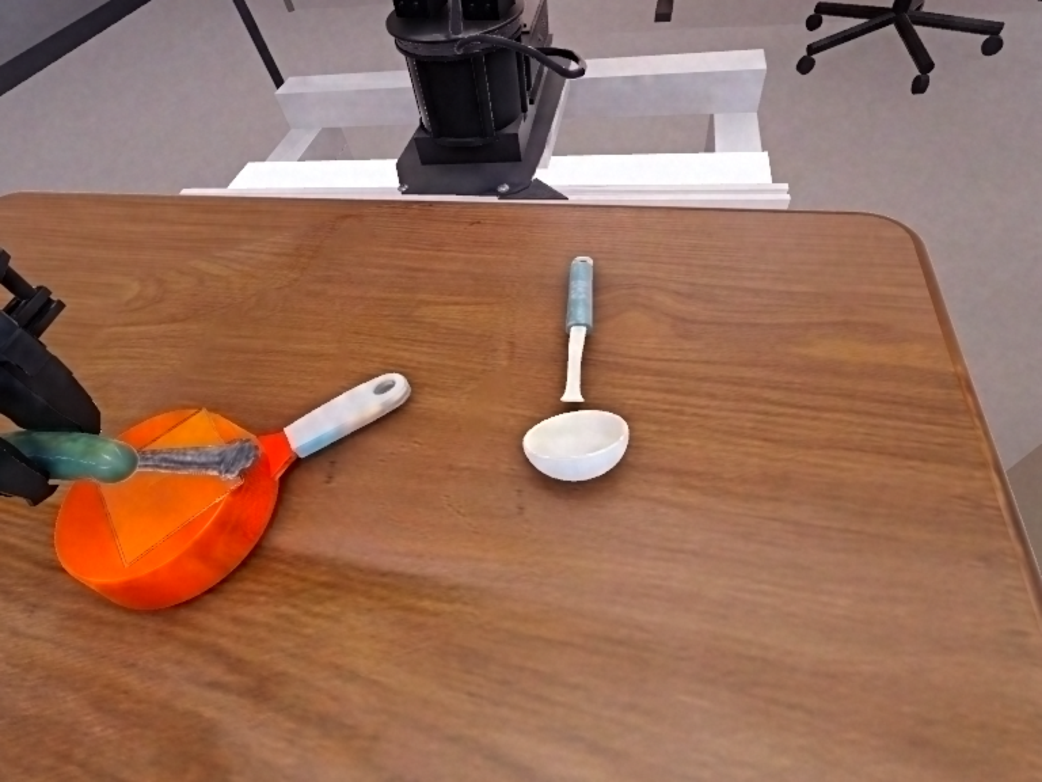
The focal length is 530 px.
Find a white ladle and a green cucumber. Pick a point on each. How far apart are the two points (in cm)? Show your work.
White ladle: at (588, 441), depth ≈ 25.2 cm
Green cucumber: at (86, 456), depth ≈ 19.2 cm
Difference across the image ≈ 18.9 cm
Depth difference = 25.2 − 19.2 = 6.0 cm
Straight-line distance = √(difference across the image² + depth difference²) = √(18.9² + 6.0²) = 19.8 cm
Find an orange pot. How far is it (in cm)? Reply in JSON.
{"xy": [158, 543], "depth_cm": 21.9}
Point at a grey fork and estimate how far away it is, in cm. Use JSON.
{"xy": [212, 455], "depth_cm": 23.6}
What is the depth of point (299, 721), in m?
0.200
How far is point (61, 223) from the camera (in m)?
0.445
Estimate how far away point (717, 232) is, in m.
0.332
